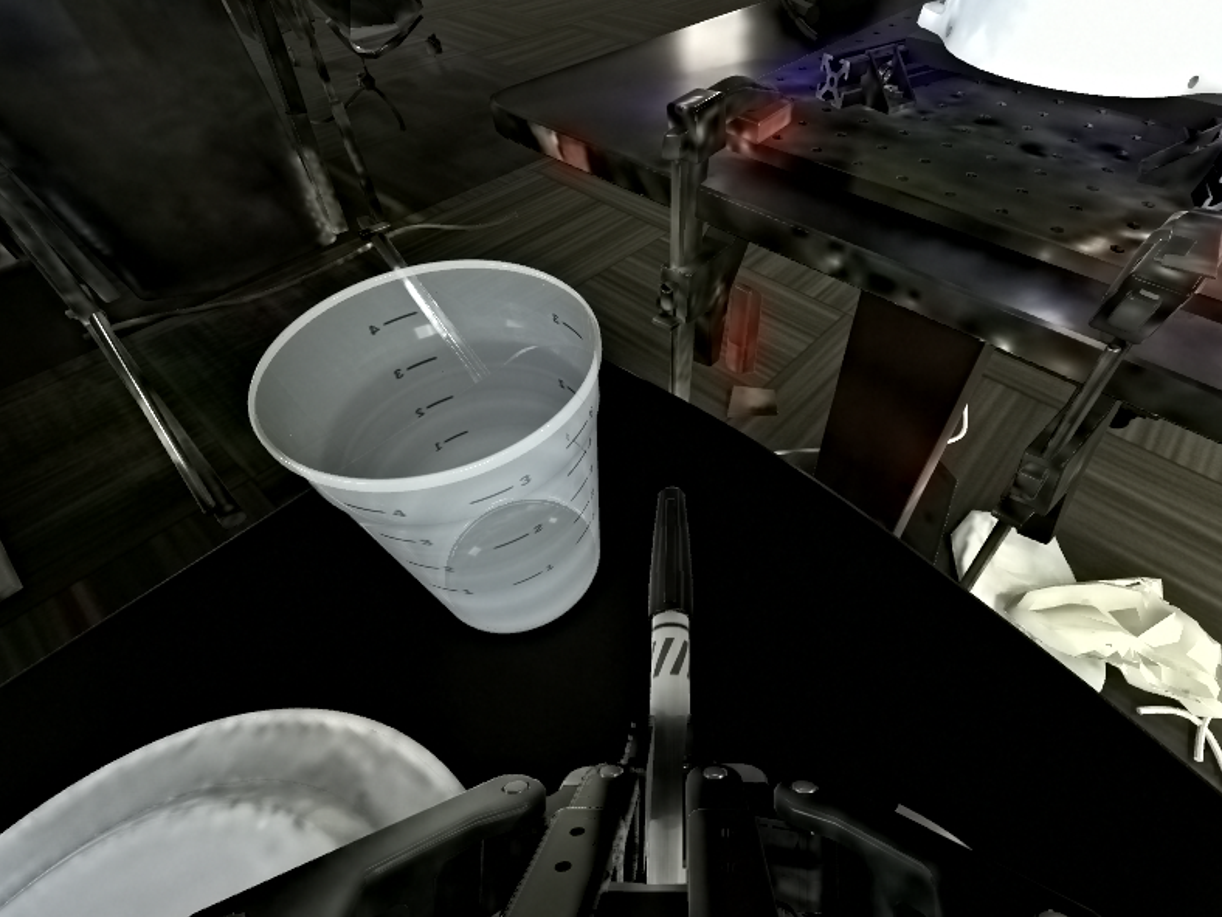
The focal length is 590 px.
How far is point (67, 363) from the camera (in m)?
1.36
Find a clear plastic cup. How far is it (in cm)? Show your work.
Pixel: (510, 548)
Edge pixels: (333, 294), (598, 526)
Size in pixels = √((598 - 333)² + (526 - 294)²) = 352 px
Real size ≈ 11.1 cm
Distance from the camera = focal length · real size / size in pixels = 590 · 11.1 / 352 = 18.6 cm
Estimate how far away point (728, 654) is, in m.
0.23
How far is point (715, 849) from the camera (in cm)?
9.1
